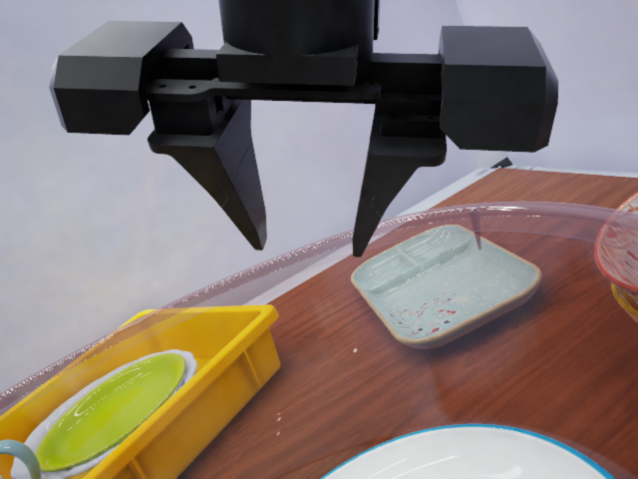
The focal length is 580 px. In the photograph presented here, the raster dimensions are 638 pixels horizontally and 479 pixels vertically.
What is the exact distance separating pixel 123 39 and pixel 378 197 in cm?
11.9

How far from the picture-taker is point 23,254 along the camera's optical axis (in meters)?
0.674

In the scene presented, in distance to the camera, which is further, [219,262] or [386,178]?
[219,262]

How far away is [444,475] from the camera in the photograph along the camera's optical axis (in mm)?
287

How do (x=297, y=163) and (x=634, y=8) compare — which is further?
(x=297, y=163)

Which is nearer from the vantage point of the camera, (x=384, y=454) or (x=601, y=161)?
(x=384, y=454)

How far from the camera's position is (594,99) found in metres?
0.691

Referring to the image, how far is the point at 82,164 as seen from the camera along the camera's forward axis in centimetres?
68.1

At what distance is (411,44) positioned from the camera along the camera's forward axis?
80.8cm

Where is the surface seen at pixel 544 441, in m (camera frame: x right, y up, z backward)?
(0.100, -0.089, -0.254)

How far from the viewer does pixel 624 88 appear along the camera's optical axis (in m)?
0.646

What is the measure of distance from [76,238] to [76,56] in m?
0.521

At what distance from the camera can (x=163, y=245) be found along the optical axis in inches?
28.72

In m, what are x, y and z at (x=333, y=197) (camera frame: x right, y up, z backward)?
(0.020, 0.059, -0.801)

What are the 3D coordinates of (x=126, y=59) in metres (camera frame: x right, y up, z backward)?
(-0.071, 0.066, -0.212)

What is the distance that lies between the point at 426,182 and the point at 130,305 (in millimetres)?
448

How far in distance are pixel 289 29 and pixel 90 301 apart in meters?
0.602

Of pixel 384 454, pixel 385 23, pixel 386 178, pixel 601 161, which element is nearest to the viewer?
pixel 386 178

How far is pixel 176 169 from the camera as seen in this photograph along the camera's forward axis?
720 millimetres

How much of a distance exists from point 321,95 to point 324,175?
57.8 centimetres

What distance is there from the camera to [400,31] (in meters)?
0.799

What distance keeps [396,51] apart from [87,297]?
0.523 meters

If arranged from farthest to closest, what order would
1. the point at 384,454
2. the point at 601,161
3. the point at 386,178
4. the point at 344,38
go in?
the point at 601,161 > the point at 384,454 > the point at 386,178 > the point at 344,38
